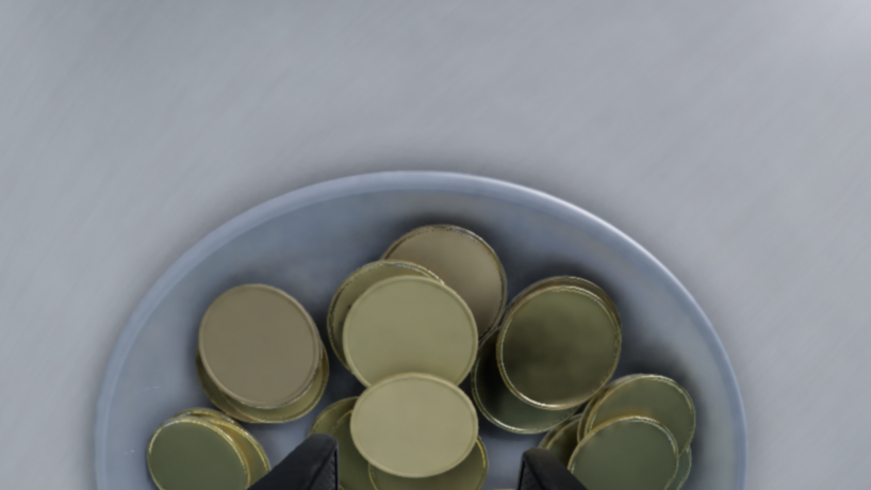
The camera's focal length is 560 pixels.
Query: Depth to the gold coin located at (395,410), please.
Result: It's about 14.3 cm away.
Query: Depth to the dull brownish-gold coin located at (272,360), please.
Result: It's about 14.4 cm away.
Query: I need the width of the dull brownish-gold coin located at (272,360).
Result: About 3.4 cm.
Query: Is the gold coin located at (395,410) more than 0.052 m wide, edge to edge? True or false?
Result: False.
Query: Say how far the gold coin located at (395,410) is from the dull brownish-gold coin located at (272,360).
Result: It's about 3.5 cm.
